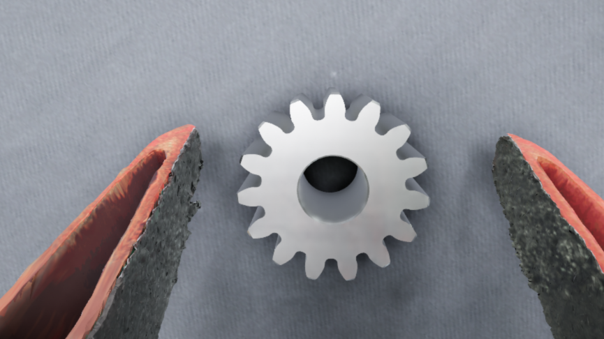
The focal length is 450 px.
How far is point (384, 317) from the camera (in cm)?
12.9
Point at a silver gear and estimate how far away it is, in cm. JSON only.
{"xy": [326, 223], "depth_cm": 9.9}
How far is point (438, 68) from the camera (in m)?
0.118
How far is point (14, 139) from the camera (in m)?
0.123
